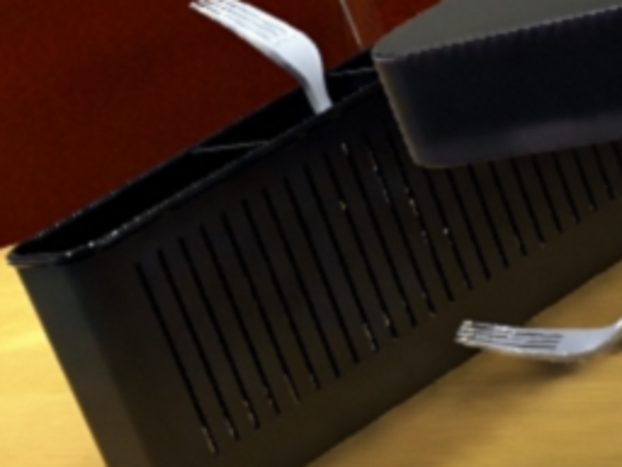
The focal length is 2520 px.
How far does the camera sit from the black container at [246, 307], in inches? 35.2
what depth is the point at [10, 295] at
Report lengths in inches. 57.5
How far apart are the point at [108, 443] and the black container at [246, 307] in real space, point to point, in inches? 2.8
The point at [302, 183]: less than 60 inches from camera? yep
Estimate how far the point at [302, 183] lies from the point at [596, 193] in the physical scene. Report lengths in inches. 5.6
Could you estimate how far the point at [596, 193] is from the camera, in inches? 39.1
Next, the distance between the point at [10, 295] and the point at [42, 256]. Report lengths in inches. 23.5
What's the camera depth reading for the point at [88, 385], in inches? 35.1
